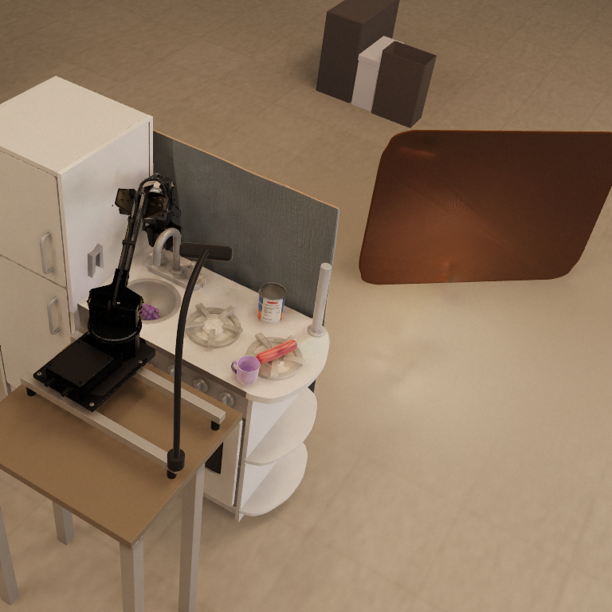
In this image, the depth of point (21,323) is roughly 2.15 meters.
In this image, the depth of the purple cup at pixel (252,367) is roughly 1.89 meters.
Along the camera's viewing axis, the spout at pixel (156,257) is 1.99 meters out.
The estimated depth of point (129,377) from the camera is 1.64 meters.
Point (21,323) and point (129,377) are 0.64 meters apart.
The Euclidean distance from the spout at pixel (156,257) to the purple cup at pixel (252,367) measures 0.35 meters.
